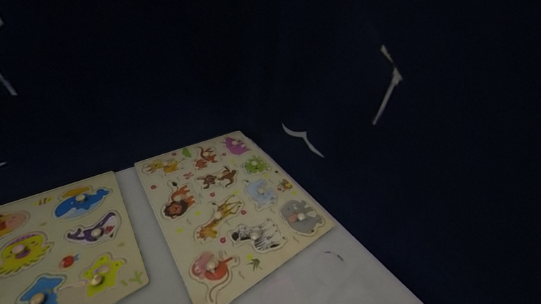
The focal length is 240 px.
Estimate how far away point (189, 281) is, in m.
0.288
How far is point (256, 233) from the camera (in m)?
0.334
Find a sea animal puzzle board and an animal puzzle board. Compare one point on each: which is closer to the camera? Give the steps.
Sea animal puzzle board: at (40, 208), depth ≈ 34.4 cm
Animal puzzle board: at (156, 193), depth ≈ 38.4 cm
Comparison: 34.4 < 38.4
Closer to the camera: sea animal puzzle board
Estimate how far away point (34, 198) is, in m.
0.355
